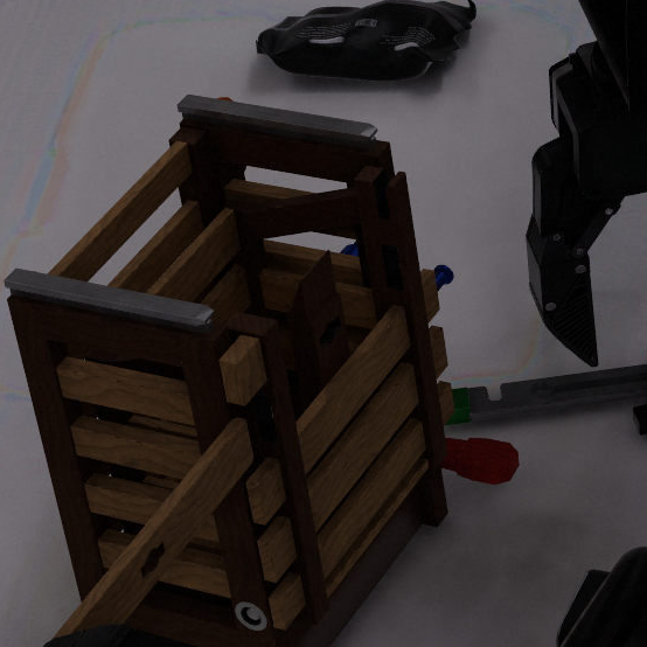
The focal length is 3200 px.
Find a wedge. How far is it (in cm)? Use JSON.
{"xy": [461, 458], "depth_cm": 152.3}
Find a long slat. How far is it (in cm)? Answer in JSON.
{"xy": [103, 609], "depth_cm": 125.7}
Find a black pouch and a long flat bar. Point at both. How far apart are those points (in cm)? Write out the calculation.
Black pouch: at (368, 53), depth ~ 188.0 cm
Long flat bar: at (565, 397), depth ~ 159.9 cm
Gap across the image ~ 21.6 cm
Depth gap = 188.0 - 159.9 = 28.1 cm
Distance = sqrt(gap across the image**2 + depth gap**2) = sqrt(21.6**2 + 28.1**2) = 35.4 cm
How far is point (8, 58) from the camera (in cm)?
198.2
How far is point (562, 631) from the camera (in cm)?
120.3
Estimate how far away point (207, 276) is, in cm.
145.6
